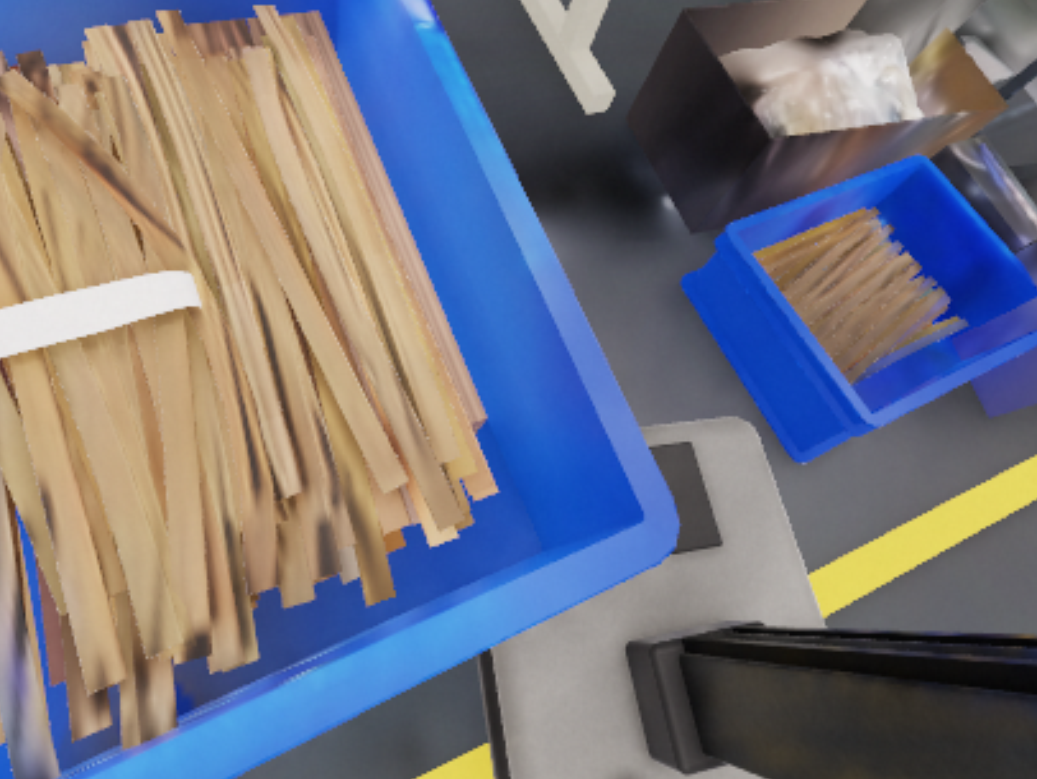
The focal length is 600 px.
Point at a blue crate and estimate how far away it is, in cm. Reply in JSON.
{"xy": [910, 208], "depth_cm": 132.5}
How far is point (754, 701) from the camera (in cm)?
56.1
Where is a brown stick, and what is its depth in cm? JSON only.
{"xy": [397, 404], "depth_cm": 39.4}
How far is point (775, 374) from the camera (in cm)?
112.3
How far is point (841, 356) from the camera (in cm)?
115.4
